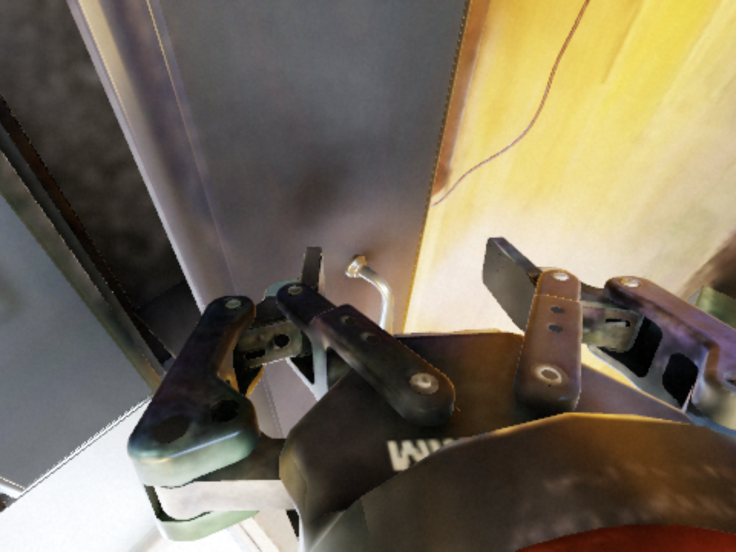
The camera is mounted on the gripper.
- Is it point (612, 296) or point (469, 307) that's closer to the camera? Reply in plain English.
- Going with point (612, 296).
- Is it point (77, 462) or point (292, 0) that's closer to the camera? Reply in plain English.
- Going with point (292, 0).
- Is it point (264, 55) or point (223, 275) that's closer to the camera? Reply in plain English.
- Going with point (264, 55).
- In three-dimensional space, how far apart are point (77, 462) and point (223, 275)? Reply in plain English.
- 140.8 cm
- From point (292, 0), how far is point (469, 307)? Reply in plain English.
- Best guess: 108.7 cm.
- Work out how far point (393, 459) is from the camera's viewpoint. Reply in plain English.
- About 7.0 cm.
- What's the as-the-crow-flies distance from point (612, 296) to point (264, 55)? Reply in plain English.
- Approximately 13.5 cm.
